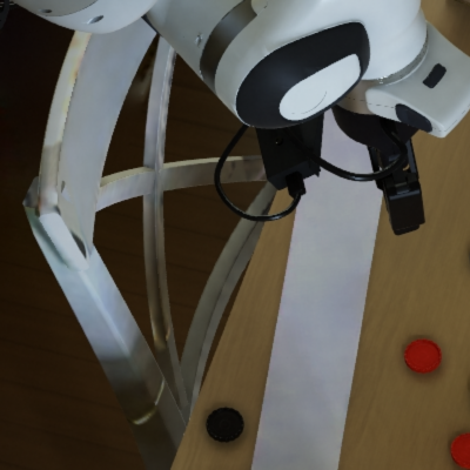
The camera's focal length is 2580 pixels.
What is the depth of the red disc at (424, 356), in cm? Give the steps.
Actual size ~ 3.2 cm
Edges: (404, 356), (441, 356)
Size in the image = 441 - 404 = 37 px
Depth = focal length * actual size / size in the image = 2580 * 3.2 / 37 = 223.1 cm
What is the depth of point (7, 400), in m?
3.067
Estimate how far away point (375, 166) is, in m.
2.062
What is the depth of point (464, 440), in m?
2.173
